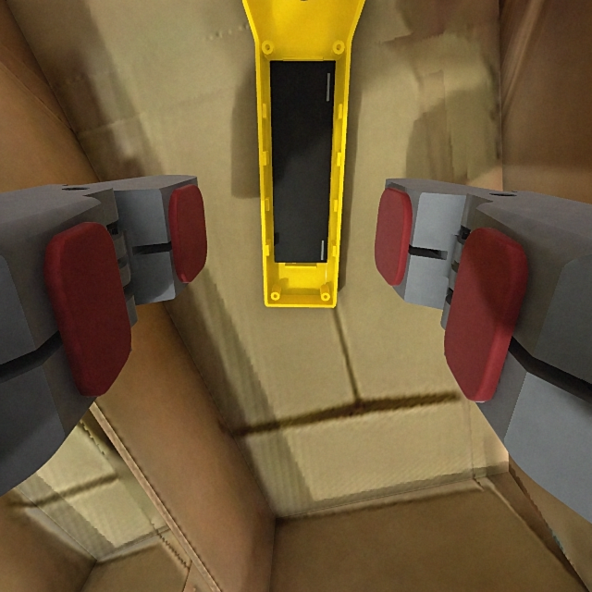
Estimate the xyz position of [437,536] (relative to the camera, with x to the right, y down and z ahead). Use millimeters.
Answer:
(93, 159, 231)

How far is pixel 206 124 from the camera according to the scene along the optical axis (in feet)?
0.579

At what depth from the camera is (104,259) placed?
6.7 centimetres

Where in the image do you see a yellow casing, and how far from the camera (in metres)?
(323,18), 0.156 metres

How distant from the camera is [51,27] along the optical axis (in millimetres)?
163

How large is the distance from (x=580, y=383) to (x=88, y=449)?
34.0 centimetres

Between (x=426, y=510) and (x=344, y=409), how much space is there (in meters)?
0.096

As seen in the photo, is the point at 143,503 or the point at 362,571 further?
the point at 143,503

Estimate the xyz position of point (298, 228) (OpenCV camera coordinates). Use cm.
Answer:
(0.1, -3.6, 18.7)

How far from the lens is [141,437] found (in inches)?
6.34

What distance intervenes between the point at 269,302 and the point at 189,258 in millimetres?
83

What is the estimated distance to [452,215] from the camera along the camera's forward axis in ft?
0.316

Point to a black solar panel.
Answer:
[305,194]

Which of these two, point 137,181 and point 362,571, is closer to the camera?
point 137,181

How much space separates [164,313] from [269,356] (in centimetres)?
7.0

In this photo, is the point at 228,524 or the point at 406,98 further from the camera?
the point at 228,524

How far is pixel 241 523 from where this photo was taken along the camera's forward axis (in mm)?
225

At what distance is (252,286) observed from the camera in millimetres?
207

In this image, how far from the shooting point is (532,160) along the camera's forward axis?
0.514 feet
